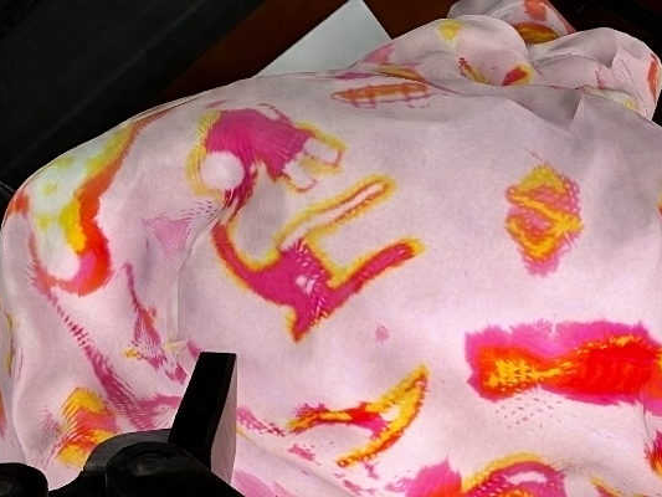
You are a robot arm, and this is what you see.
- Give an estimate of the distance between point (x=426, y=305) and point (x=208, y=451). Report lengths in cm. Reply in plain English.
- distance from point (x=426, y=305) to point (x=208, y=451) is roughly 16.8 cm
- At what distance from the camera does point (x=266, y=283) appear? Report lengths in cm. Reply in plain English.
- The photo places point (x=266, y=283) at a depth of 29.1 cm.
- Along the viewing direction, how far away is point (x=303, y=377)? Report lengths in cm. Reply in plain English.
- The photo places point (x=303, y=377) at a depth of 28.5 cm.
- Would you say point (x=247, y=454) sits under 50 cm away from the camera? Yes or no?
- yes
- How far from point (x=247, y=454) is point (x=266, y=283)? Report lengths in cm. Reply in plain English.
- The Euclidean distance from point (x=266, y=283) to point (x=247, y=454) measures 7.7 cm.
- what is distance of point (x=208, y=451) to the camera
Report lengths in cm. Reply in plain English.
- In this image, the depth of point (x=208, y=451) is roughly 11.8 cm.
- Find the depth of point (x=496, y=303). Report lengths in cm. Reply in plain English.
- The estimated depth of point (x=496, y=303) from the camera is 28.3 cm.
